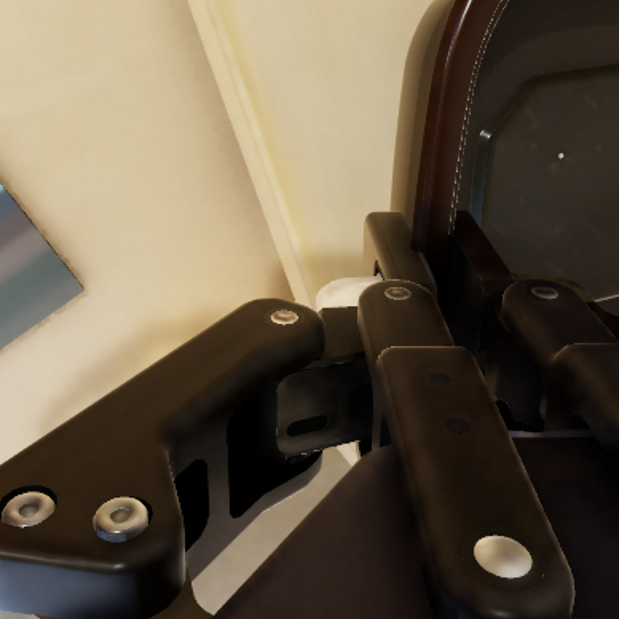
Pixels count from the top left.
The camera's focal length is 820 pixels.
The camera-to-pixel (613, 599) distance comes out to 7.8 cm.
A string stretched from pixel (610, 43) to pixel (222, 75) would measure 9.7 cm.
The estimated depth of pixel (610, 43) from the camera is 19.8 cm.
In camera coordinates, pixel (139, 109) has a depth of 22.6 cm.
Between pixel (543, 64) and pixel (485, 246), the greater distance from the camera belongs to pixel (543, 64).
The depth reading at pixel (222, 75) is 20.5 cm.
